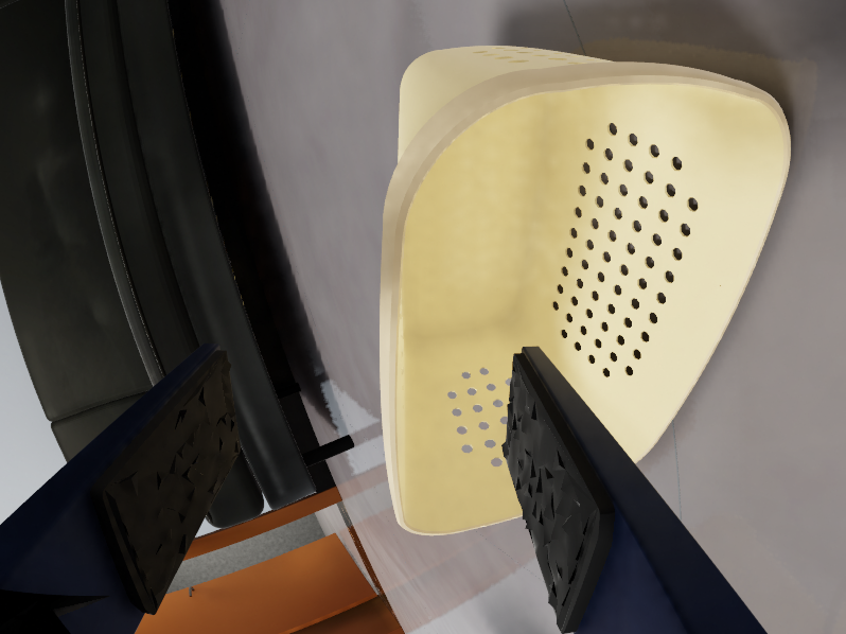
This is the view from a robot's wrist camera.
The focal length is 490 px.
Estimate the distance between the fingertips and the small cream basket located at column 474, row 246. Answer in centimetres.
18.1 cm

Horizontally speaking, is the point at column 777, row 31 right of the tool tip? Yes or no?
yes

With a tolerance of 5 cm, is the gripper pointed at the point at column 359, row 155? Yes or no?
no

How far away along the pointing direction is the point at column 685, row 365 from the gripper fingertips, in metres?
0.088 m

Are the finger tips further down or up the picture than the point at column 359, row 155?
down

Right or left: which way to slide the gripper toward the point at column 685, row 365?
right

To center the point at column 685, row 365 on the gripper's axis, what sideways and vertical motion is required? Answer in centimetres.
13.5 cm right; 3.6 cm down

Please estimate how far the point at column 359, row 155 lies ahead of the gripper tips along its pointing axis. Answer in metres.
0.394 m

